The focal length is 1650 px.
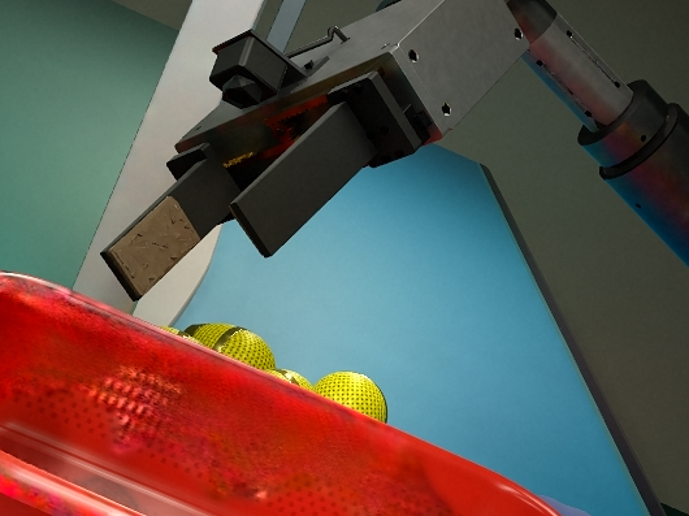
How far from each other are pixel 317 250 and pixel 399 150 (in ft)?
3.313

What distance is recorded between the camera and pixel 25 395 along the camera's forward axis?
845 millimetres

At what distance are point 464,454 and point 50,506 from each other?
0.643 m

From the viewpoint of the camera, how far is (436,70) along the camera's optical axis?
0.695 m

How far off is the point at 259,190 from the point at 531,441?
2.411 ft

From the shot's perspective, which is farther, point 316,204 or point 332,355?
point 332,355

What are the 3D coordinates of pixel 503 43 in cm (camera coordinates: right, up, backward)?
(7.0, 9.5, -73.0)

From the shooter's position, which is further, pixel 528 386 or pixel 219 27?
pixel 528 386

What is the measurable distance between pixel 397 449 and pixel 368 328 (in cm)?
58.2

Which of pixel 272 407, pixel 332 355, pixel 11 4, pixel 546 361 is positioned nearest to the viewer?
pixel 272 407

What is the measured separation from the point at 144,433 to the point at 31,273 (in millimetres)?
349

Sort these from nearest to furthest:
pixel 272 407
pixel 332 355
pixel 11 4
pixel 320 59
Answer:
pixel 320 59 → pixel 272 407 → pixel 332 355 → pixel 11 4

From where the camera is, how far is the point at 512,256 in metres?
2.206

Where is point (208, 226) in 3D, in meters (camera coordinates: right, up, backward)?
(-0.061, 0.014, -0.744)

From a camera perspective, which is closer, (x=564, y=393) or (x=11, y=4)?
(x=564, y=393)

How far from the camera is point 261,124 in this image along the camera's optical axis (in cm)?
74.4

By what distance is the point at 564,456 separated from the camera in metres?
1.337

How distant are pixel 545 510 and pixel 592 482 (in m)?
0.424

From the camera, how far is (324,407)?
2.869 ft

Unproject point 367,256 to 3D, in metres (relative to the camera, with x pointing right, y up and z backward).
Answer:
(0.024, 0.001, -1.773)

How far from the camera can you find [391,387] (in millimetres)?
1307

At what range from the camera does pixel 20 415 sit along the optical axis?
2.779 ft

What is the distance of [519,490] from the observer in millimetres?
895
